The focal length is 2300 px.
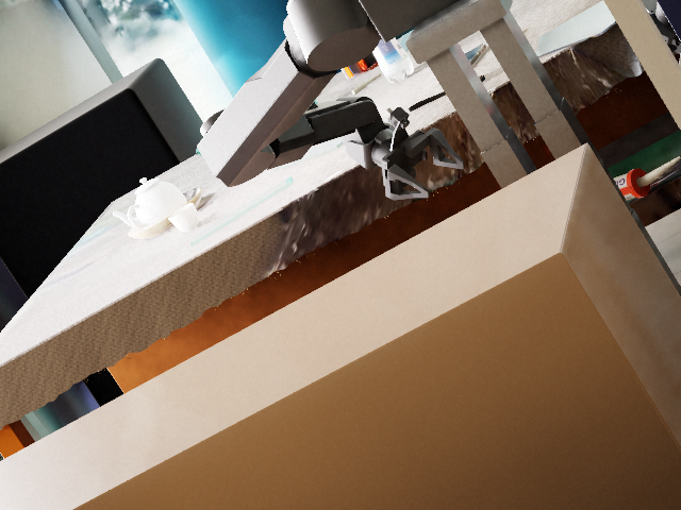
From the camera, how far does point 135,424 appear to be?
2956mm

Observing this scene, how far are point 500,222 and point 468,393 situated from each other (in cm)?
29.0

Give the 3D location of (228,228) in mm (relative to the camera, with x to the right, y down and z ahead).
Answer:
(-216, -50, 4428)

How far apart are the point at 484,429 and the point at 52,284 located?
2577mm

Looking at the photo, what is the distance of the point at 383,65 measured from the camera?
4.840 meters

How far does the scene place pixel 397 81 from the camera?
4.858m

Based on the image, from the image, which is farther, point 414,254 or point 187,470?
point 414,254

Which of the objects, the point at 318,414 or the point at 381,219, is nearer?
the point at 318,414

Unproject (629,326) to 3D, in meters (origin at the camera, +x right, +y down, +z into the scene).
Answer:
(0.333, 0.083, 2.649)

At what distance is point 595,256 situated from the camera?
8.753ft

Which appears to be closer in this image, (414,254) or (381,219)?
(414,254)

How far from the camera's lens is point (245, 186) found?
4.768 m

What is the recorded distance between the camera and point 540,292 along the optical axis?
2554 mm

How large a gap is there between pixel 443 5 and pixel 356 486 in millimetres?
1051

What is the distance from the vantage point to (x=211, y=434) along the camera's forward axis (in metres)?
2.690

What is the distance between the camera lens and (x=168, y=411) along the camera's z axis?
2.915 meters

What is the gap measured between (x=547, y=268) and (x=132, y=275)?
212.7 cm

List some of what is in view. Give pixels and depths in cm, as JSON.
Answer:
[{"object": "mirror", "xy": [550, 41], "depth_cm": 423.8}, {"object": "glass strip", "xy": [252, 204], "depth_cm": 448.3}, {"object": "white tea cup", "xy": [179, 218], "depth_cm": 464.8}, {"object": "white plate", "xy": [138, 231], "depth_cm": 493.9}]
